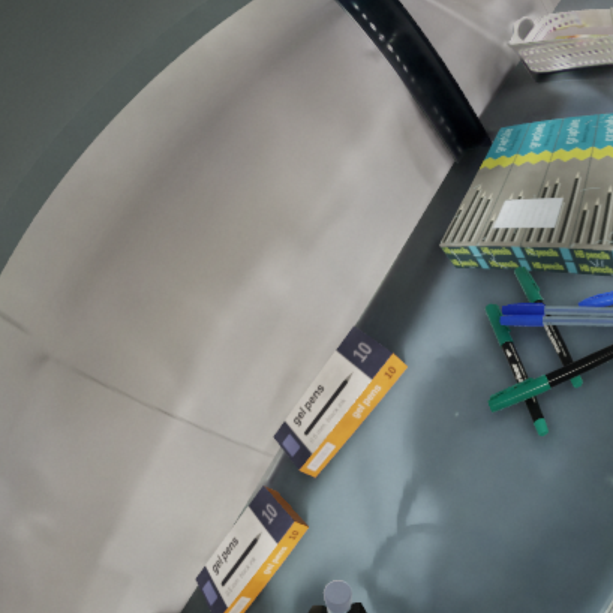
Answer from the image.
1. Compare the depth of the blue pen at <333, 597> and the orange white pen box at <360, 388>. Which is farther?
the orange white pen box
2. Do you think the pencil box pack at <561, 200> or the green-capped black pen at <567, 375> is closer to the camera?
the green-capped black pen
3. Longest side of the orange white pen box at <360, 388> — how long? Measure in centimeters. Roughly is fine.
16 cm
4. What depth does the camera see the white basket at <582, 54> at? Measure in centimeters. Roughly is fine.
39 cm
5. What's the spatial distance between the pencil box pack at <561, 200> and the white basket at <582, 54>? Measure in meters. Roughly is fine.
0.36 m
